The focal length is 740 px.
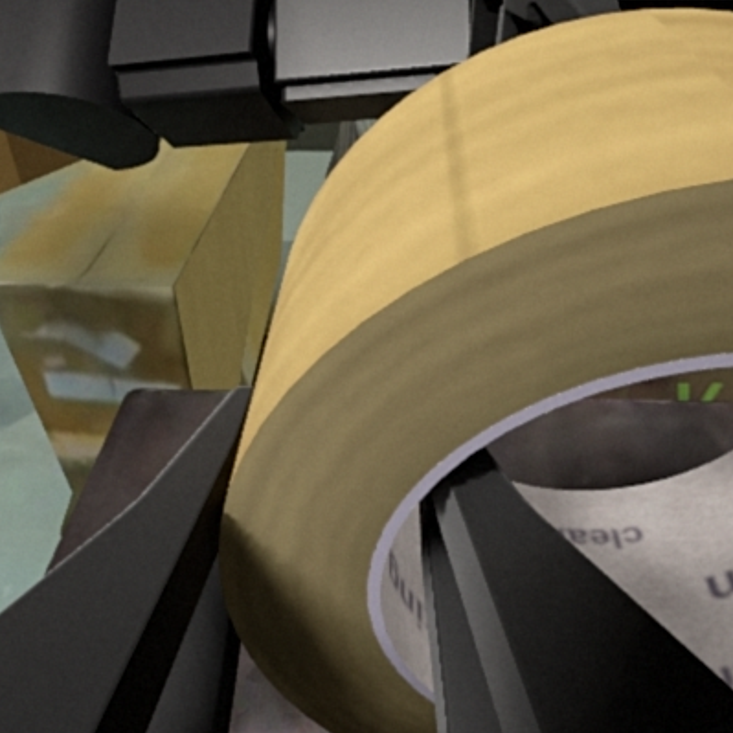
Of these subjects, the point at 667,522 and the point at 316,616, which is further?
the point at 667,522

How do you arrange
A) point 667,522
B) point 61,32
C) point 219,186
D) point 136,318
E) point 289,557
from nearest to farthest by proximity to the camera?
point 289,557
point 667,522
point 61,32
point 136,318
point 219,186

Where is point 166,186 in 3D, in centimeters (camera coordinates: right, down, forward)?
(-25.5, -23.0, 91.5)

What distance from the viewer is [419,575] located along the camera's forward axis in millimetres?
116

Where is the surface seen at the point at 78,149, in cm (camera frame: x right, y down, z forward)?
(-17.1, -12.8, 42.2)

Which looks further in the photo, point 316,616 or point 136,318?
point 136,318

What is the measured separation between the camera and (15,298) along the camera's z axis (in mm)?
775

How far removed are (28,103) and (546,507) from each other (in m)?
0.345

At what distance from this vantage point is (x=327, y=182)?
0.106 m

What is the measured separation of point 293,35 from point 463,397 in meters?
0.328

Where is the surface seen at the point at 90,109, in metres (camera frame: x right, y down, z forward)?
(-0.144, -0.135, 0.371)

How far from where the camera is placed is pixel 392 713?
0.110 meters

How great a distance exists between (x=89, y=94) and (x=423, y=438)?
35.6 cm

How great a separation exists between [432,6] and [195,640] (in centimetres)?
31.7

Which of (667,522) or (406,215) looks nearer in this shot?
(406,215)

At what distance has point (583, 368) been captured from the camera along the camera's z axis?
67 millimetres

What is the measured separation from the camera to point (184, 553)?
0.072 m

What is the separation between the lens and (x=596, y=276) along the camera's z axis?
0.061m

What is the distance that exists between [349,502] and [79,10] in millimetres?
377

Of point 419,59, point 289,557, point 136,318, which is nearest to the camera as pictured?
point 289,557

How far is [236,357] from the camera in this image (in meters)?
1.031

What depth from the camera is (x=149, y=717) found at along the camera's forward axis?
0.213 ft

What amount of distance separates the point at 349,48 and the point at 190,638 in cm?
30.9
